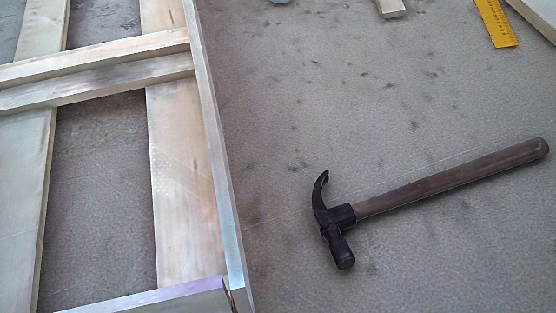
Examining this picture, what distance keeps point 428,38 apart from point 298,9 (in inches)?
9.72

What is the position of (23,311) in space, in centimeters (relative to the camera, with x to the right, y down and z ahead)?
(-29.5, 18.0, 65.2)

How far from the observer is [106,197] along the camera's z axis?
80.2 cm

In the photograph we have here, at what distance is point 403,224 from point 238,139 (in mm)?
278

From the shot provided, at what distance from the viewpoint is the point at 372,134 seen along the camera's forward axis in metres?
0.837

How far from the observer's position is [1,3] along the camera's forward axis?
115.7 centimetres

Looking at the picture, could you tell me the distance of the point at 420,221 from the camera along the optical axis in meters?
0.732

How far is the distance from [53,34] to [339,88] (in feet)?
1.690

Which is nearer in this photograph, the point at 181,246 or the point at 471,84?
the point at 181,246

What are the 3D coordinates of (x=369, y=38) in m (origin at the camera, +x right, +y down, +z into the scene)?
(0.159, -0.205, 0.978)

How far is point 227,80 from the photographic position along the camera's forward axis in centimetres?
93.8

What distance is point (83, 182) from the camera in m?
0.824

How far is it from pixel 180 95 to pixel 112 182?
16.6cm

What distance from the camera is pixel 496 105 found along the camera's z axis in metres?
0.850

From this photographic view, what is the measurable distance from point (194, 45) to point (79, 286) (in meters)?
0.361

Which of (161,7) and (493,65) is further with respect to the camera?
(161,7)

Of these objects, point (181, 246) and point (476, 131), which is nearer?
point (181, 246)

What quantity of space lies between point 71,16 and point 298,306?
2.472ft

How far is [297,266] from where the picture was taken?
707 millimetres

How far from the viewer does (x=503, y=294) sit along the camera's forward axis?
0.659 m

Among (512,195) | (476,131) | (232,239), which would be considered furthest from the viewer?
(476,131)

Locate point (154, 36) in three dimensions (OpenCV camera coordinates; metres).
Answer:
(-0.201, -0.195, 0.914)

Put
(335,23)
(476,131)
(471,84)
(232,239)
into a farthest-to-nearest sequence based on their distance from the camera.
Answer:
(335,23) → (471,84) → (476,131) → (232,239)
